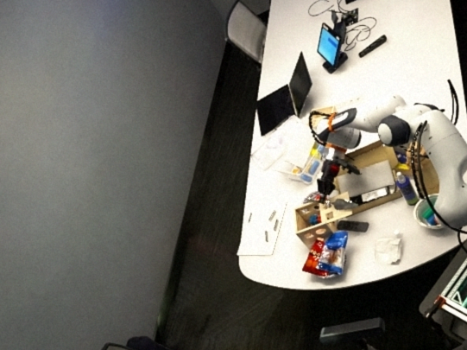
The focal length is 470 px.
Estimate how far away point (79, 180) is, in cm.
301.4
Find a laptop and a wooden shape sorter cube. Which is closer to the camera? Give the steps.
Laptop: at (276, 108), depth ≈ 278.6 cm
Wooden shape sorter cube: at (306, 232), depth ≈ 199.1 cm
Compare the depths: 199.1 < 278.6
Closer to the camera: wooden shape sorter cube
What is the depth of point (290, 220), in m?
2.251
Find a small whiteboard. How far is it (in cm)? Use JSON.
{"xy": [259, 217], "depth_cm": 236.8}
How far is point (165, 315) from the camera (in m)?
3.416
